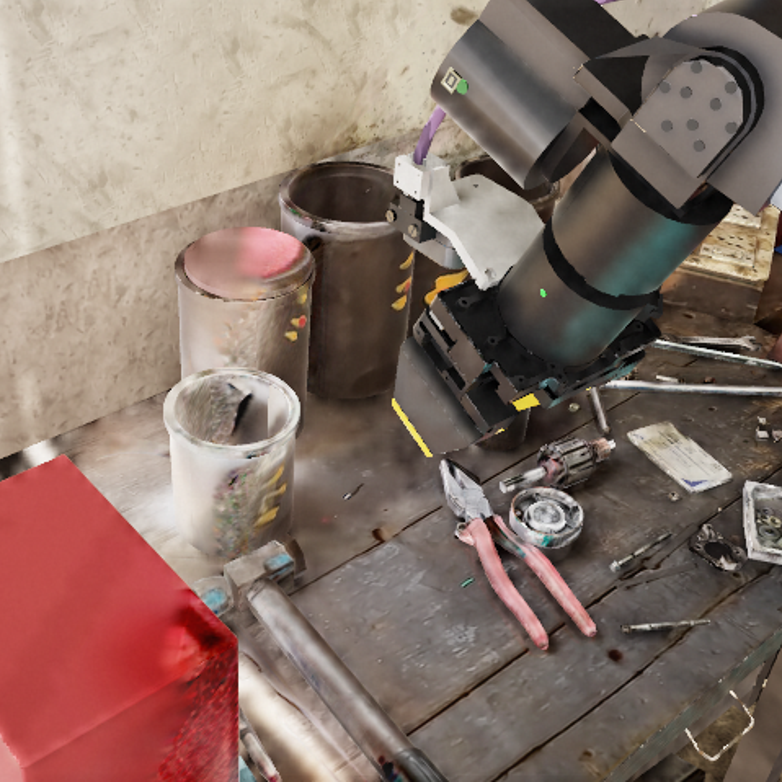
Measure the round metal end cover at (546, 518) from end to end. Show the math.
Physical size ≈ 6.0 cm
Edges: (509, 518), (584, 518)
Size in pixels = 584 - 509 = 75 px
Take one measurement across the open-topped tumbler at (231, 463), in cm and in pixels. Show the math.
Physical size ≈ 15.0 cm
Edges: (231, 367), (231, 558)
Size in pixels = 558 - 367 = 191 px
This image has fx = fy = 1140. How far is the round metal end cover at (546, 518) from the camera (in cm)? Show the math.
Distance = focal length × physical size / size in pixels = 1140 × 6.0 / 75 = 91.2 cm
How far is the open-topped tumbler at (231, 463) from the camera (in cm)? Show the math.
Distance = focal length × physical size / size in pixels = 1140 × 15.0 / 191 = 89.5 cm
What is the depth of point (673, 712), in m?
0.795
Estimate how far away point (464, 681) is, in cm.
80.9
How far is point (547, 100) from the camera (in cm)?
45.7
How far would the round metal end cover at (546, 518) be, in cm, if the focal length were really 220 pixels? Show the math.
Distance = focal length × physical size / size in pixels = 220 × 6.0 / 75 = 17.6 cm
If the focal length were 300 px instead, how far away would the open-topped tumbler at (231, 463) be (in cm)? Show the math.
Distance = focal length × physical size / size in pixels = 300 × 15.0 / 191 = 23.6 cm
